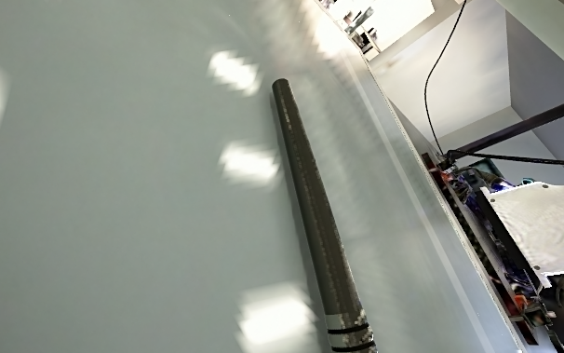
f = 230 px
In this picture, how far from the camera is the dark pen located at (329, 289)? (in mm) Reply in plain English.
The dark pen located at (329, 289) sits about 61 millimeters away.

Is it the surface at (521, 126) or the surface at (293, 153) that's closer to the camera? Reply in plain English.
It looks like the surface at (293, 153) is nearer.

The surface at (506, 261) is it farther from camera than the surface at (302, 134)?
Yes

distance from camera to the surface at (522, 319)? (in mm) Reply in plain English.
301 millimeters from the camera.

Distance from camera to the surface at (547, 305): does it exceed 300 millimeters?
Yes

